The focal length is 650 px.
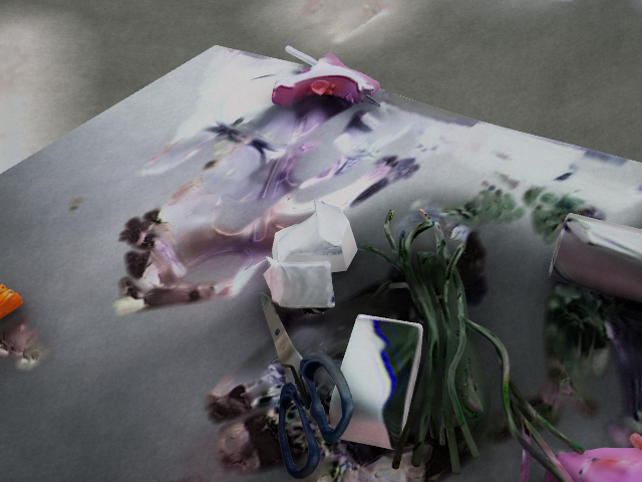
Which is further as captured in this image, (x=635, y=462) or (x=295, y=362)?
(x=295, y=362)

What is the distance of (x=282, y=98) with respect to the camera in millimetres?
775

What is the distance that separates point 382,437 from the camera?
0.452m

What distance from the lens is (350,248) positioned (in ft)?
1.917

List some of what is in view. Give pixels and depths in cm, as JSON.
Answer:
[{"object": "pink glue gun", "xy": [307, 83], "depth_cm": 78.0}, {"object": "white block", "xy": [293, 282], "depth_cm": 52.2}, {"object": "long cylinder roll", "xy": [602, 249], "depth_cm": 52.6}, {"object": "blue scissors", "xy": [308, 364], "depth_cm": 47.8}]

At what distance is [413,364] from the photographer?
46.1cm

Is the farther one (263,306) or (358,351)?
(263,306)

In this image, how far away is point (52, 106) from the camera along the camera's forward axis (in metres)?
2.189

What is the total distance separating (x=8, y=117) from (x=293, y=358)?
200.5cm

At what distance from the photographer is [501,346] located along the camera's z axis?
47.9 cm

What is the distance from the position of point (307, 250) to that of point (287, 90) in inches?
10.82

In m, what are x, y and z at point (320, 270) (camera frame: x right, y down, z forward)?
(0.000, 0.024, 0.523)

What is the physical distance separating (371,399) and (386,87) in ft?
6.103

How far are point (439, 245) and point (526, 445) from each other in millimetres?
196

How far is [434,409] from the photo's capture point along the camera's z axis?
0.458 metres

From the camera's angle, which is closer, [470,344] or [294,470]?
[294,470]

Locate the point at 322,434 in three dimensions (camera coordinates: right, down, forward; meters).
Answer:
(0.001, 0.131, 0.439)

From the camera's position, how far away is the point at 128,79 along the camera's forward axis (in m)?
2.293
